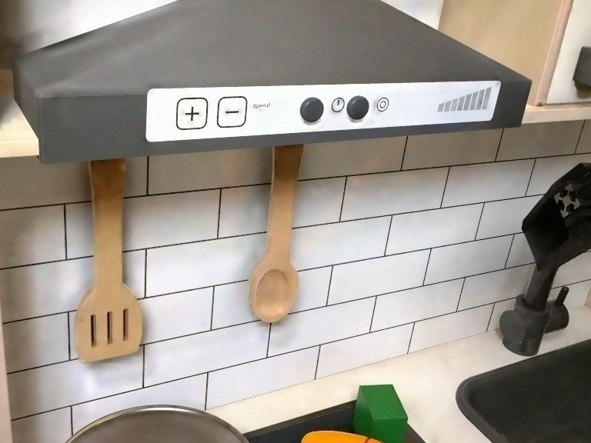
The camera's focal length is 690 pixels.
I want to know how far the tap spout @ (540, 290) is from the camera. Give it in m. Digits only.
0.619
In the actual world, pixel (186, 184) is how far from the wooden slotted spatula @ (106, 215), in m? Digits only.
0.061
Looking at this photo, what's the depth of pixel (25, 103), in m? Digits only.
0.296
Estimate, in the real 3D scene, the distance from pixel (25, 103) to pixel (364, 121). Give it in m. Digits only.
0.159
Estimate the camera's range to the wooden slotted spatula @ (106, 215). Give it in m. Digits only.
0.398
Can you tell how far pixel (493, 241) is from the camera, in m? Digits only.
0.615
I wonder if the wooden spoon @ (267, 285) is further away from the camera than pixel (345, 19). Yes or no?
yes
